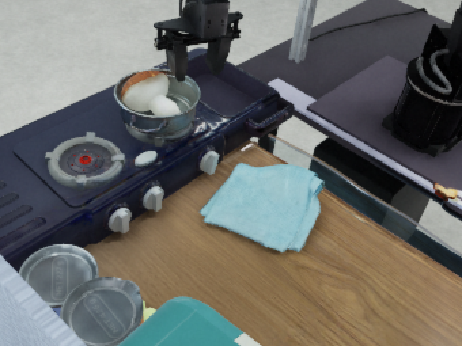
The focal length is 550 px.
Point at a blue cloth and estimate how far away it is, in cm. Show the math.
Location: (291, 198)
Opposite edges: (224, 182), (315, 219)
Span in the image = √((315 - 224)² + (219 - 182)²) = 98 px
True span ≈ 12.0 cm
Depth = focal length · true span / span in the image = 550 · 12.0 / 98 = 67.3 cm
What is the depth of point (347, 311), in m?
0.565
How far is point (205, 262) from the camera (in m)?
0.590
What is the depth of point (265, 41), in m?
2.297
